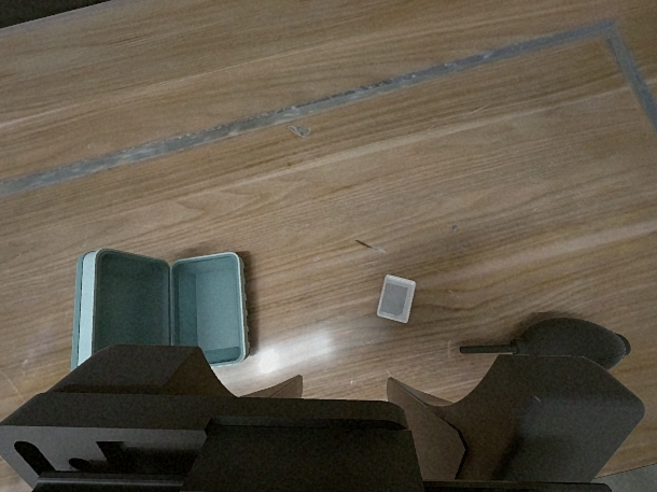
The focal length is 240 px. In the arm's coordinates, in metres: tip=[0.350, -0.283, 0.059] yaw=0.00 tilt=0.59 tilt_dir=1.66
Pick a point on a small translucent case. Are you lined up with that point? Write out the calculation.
Small translucent case: pixel (399, 299)
Where the gripper would land: (350, 346)
Gap right in the picture ~ 0.051 m
Gap up in the picture ~ 0.051 m
Picture right, in the arm's axes = (cos(yaw), sin(yaw)) = (cos(0.00), sin(0.00)) = (1.000, 0.000)
Picture up, in the arm's axes = (-sin(yaw), cos(yaw)) = (0.000, 1.000)
Move = gap right * picture right + gap up * picture up = 0.051 * (1.000, 0.000) + 0.051 * (0.000, 1.000) = (0.051, 0.051) m
Goal = tip + move = (0.350, -0.283) + (0.051, 0.051) = (0.401, -0.232) m
Length of the move = sqrt(0.051**2 + 0.051**2) = 0.072 m
Lined up (within 0.02 m)? 0.072 >= 0.02, so no
